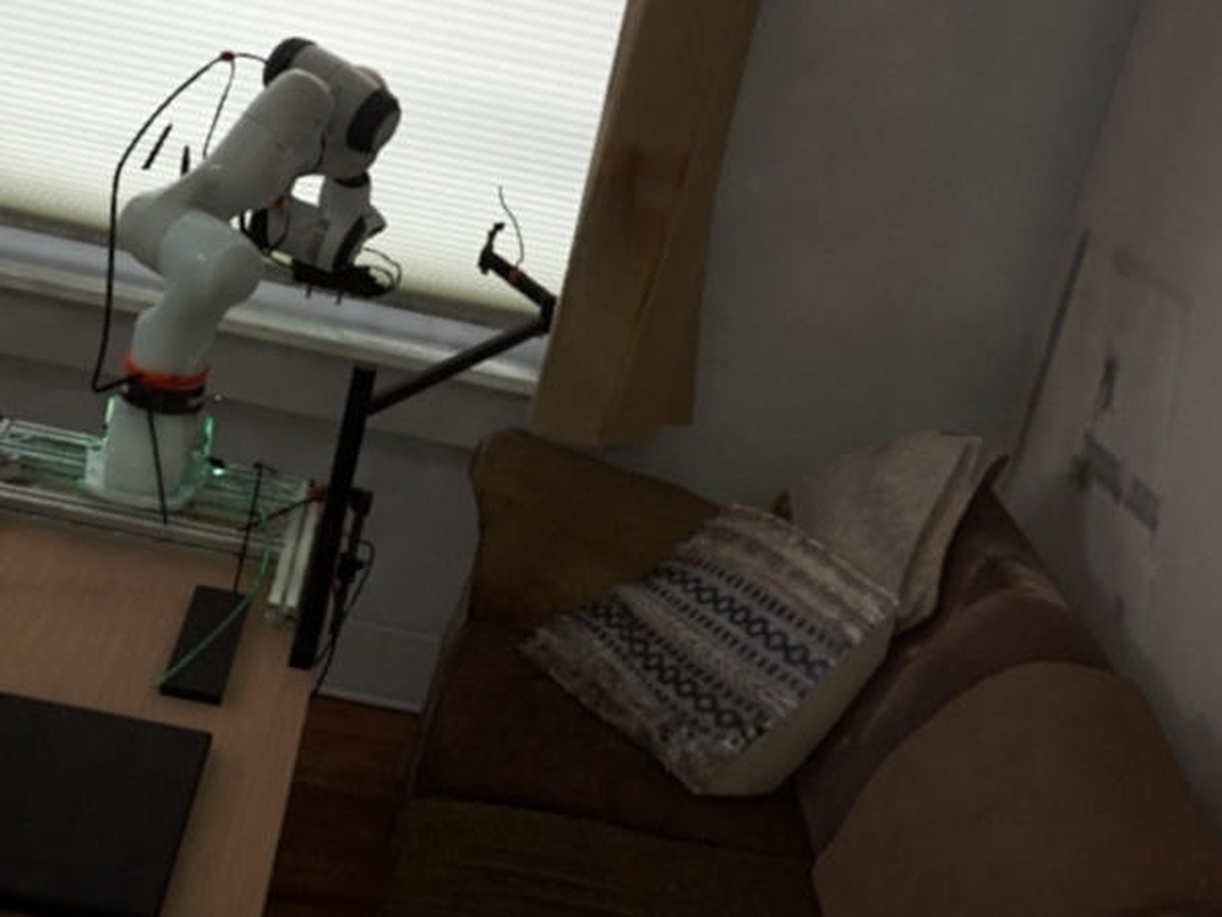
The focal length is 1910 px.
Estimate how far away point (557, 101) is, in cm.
334.2
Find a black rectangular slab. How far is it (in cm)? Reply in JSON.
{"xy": [70, 791], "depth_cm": 203.1}
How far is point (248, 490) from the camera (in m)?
2.732
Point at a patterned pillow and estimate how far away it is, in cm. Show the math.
Location: (725, 707)
Opposite edges: (630, 740), (802, 532)
Apparent span = √((802 − 630)² + (740 − 532)²) = 270 px
Real span ≈ 43.1 cm
Distance = focal length × real span ÷ apparent span = 1910 × 43.1 ÷ 270 = 304.9 cm
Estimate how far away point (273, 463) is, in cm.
365.3
